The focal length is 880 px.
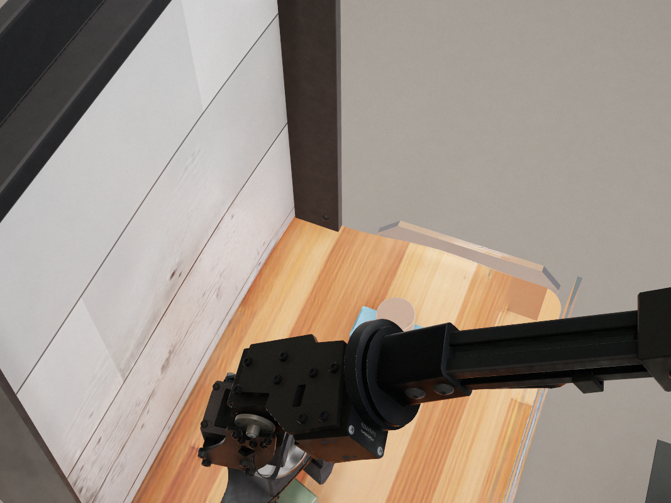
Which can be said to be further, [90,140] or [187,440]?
[187,440]

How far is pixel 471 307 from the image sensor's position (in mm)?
719

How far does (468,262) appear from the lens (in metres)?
0.743

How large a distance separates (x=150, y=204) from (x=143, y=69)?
3.48 inches

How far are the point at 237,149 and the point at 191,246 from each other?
0.243ft

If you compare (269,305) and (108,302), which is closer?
(108,302)

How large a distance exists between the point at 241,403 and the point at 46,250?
0.387 feet

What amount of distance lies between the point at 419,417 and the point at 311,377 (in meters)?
0.287

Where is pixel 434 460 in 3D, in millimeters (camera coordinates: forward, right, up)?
(648, 74, -155)

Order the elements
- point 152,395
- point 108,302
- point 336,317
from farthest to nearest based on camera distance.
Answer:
point 336,317, point 152,395, point 108,302

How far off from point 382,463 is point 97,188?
1.039 ft

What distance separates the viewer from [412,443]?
65.5 centimetres

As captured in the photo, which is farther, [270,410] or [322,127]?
[322,127]

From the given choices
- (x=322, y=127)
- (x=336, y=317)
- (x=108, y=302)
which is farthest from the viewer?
(x=336, y=317)

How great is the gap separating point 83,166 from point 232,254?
0.250 meters

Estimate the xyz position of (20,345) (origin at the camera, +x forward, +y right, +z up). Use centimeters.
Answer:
(42.2, -15.1, -4.5)

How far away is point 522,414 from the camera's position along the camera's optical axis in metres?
0.667

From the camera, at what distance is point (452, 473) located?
2.107ft

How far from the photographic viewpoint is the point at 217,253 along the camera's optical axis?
2.087ft

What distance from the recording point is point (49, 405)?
0.469m

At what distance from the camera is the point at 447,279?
2.409ft

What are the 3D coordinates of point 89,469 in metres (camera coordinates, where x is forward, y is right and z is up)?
(0.545, -0.152, -0.135)

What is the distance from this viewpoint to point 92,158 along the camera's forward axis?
0.430 m
